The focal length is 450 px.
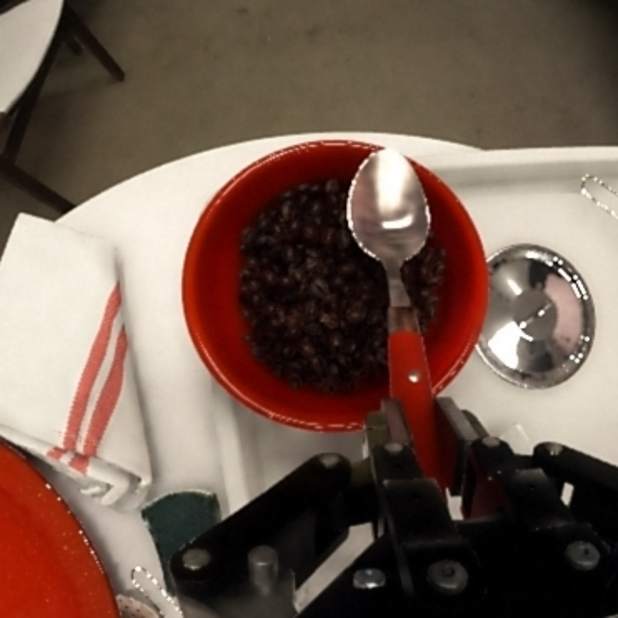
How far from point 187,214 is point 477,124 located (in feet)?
3.591

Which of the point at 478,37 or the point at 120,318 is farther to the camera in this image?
the point at 478,37

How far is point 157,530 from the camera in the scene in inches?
9.68

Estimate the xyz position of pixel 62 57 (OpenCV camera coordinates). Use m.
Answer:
(-0.891, -0.895, 1.278)

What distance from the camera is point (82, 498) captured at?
26.7 centimetres

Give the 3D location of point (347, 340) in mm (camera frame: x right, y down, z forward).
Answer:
(21, 18, 252)

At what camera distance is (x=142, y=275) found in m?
0.300

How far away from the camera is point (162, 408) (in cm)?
27.9

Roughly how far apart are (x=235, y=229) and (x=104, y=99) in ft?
4.204

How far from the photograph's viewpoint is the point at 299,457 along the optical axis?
26.4cm

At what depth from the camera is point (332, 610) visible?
0.216ft

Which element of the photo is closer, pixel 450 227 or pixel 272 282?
pixel 450 227

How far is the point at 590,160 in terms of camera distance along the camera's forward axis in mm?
274

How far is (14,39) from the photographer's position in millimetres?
818

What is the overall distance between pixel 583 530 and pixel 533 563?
0.012m

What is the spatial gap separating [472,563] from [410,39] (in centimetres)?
148.0

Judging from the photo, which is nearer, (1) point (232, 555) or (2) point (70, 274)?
(1) point (232, 555)
